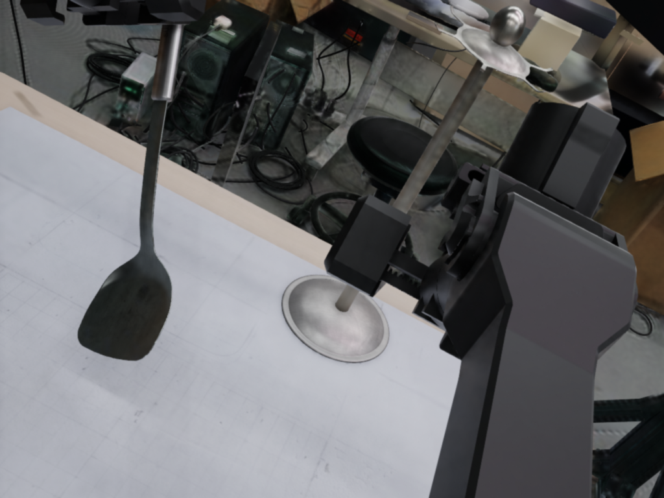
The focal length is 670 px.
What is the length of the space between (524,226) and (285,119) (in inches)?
81.13

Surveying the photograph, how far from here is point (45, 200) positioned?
838 mm

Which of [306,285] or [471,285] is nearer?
[471,285]

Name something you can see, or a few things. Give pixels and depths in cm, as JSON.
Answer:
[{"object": "silver utensil stand", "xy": [342, 322], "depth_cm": 84.7}, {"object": "spatula", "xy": [146, 287], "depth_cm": 63.8}]

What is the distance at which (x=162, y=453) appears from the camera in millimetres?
644

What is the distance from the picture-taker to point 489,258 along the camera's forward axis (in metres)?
0.265

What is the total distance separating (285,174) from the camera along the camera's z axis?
2293mm

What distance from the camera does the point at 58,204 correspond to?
2.758ft

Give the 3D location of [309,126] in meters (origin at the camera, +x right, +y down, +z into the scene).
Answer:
(-0.087, -0.475, 2.601)

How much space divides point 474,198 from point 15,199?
68.0cm

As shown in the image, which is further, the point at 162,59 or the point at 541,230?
the point at 162,59

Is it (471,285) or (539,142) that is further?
(539,142)

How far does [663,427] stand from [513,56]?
1.292m

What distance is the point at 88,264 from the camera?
0.786 meters

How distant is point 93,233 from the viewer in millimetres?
826

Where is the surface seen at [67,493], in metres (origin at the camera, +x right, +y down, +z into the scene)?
(-0.229, 0.212, 0.583)

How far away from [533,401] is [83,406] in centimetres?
53.7

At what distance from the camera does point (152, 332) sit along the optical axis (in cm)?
60.4
